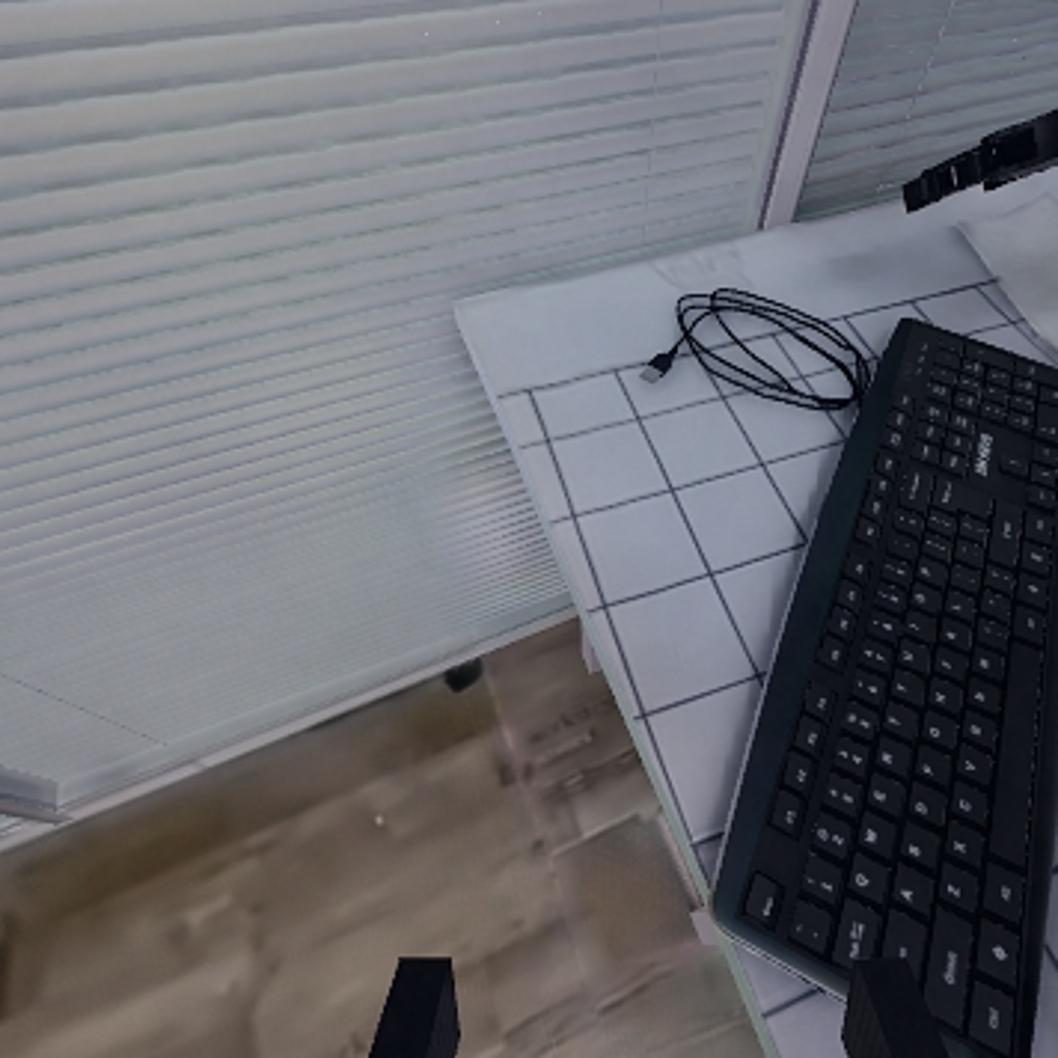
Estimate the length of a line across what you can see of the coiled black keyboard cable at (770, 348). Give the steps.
Real size ~ 14.4 cm
Endpoints: (683, 334), (867, 365)
Size in the image = sqrt((867 - 683)**2 + (365 - 334)**2) = 187 px
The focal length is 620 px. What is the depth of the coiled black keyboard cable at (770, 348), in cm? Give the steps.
Depth = focal length * real size / size in the image = 620 * 14.4 / 187 = 47.7 cm
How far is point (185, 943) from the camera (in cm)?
88.5
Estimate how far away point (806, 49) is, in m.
0.496
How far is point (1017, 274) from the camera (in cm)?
56.6
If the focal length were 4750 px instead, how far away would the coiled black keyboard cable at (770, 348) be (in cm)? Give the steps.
Depth = focal length * real size / size in the image = 4750 * 14.4 / 187 = 365.8 cm
